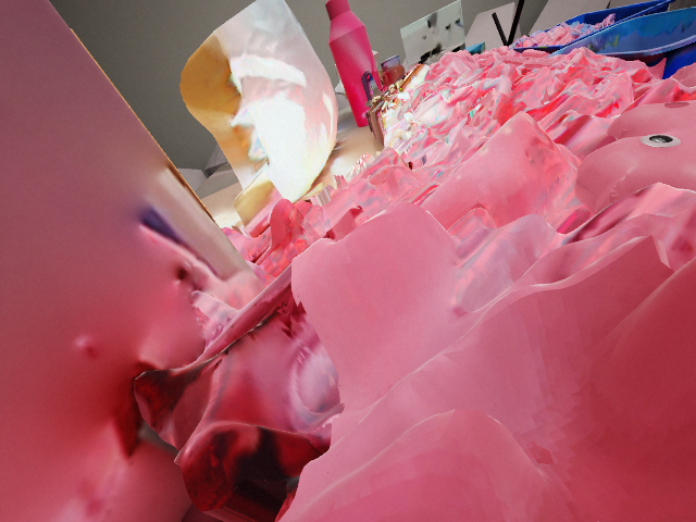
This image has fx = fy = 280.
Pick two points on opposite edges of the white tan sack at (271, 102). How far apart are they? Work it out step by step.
Physical size ≈ 30.8 cm
Opposite edges: (216, 141), (323, 67)
Size in pixels = √((323 − 216)² + (141 − 67)²) = 130 px
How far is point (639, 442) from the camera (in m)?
0.079
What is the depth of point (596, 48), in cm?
57.3
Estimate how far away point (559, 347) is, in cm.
10.2
